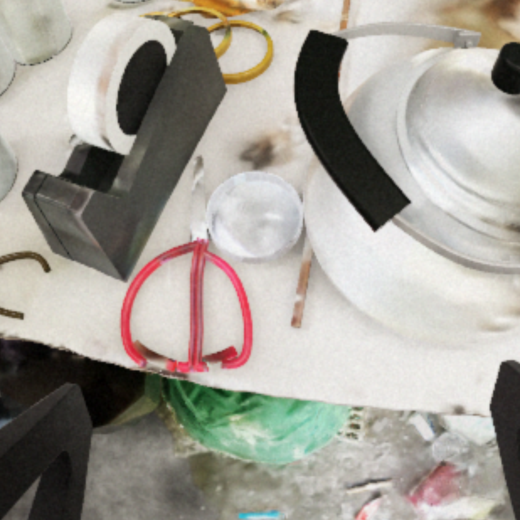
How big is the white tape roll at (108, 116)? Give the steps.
Physical size ≈ 8.7 cm
Edges: (85, 141), (142, 16)
Size in the image = √((142 − 85)² + (141 − 16)²) = 137 px
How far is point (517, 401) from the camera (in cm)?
9.6
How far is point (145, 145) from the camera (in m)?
0.36
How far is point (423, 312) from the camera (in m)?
0.30
